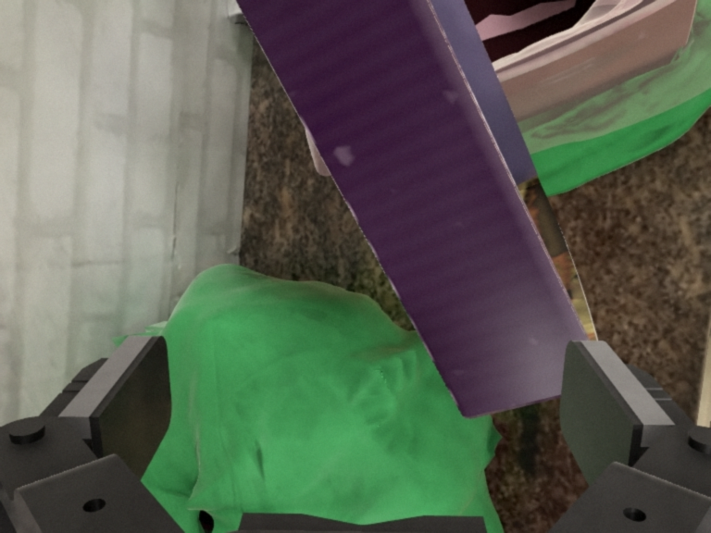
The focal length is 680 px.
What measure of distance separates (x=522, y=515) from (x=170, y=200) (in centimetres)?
48.9

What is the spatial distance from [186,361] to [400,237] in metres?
0.378

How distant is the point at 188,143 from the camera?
0.716 meters

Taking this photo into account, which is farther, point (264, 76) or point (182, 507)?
point (264, 76)

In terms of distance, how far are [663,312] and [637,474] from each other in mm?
608

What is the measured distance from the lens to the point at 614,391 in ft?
0.386

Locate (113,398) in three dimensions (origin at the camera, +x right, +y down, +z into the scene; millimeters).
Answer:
(-41, 22, 115)

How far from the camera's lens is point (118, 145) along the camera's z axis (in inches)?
24.64

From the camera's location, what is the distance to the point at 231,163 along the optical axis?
791mm

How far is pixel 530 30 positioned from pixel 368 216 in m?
0.463

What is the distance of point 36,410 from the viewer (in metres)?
0.577

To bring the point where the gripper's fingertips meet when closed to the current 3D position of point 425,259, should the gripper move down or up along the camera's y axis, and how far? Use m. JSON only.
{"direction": "up", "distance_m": 0.025}

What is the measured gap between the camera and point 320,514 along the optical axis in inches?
19.01

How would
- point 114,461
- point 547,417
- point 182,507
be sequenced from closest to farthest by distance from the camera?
point 114,461, point 182,507, point 547,417

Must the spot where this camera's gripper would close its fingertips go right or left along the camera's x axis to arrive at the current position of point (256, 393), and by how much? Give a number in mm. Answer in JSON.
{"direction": "left", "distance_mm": 74}

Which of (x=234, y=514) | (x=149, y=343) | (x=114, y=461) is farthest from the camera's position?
(x=234, y=514)

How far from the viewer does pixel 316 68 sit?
20.4 centimetres

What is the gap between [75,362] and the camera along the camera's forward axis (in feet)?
2.000

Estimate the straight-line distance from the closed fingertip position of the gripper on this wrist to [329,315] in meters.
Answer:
0.435

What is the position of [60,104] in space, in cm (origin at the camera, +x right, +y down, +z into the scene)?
(-24.4, -13.5, 56.1)

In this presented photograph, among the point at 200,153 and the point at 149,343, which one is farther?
the point at 200,153

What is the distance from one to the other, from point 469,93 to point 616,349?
20.58 inches

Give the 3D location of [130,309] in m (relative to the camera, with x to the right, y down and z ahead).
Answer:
(-0.222, 0.042, 0.666)

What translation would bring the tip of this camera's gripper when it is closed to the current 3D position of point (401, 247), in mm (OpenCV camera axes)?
(13, -29, 69)

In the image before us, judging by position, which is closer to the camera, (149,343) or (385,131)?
(149,343)

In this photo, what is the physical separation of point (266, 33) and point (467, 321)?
0.112 meters

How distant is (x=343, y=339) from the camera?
0.567 metres
